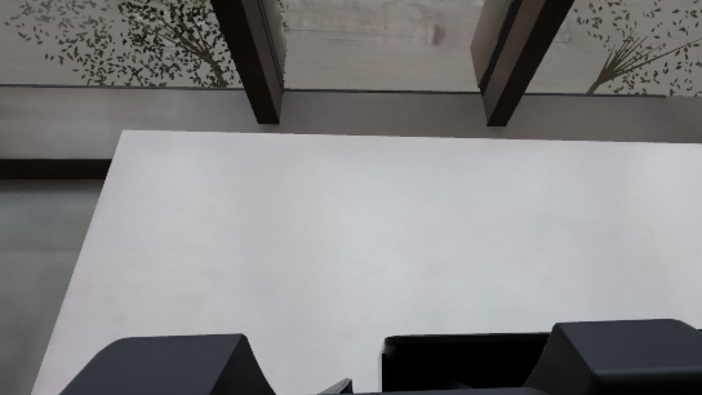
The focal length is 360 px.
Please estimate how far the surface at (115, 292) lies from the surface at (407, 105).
Roughly 110.0 cm
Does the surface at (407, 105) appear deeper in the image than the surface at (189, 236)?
Yes
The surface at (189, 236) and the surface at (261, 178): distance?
Roughly 8.3 cm
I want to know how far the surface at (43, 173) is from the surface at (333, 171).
Roughly 129.5 cm
